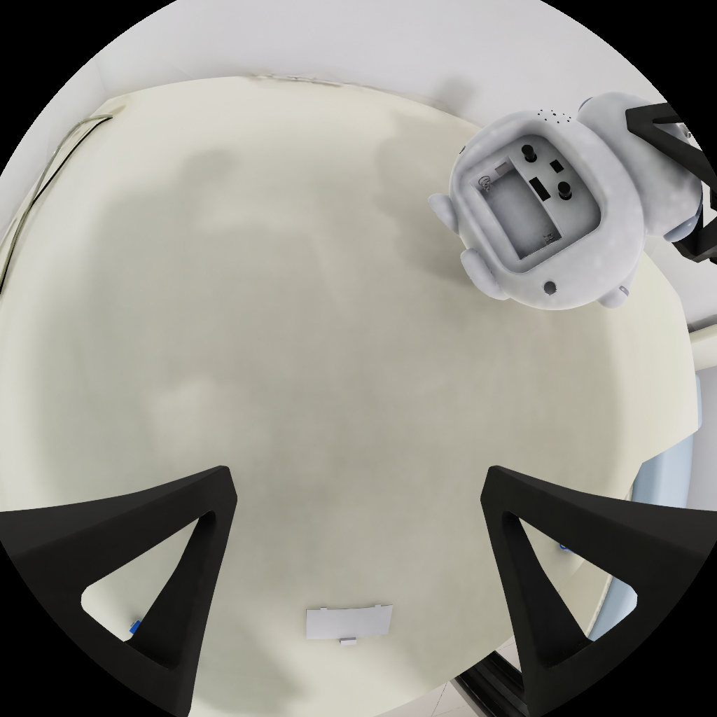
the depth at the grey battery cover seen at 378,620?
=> 12.9 centimetres
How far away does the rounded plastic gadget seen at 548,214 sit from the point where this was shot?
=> 11.6 centimetres
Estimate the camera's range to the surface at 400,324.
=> 17.7 centimetres
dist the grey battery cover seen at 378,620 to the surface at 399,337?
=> 19.7 centimetres
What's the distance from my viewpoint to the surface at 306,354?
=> 15.9 centimetres
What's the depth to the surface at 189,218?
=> 15.9 centimetres
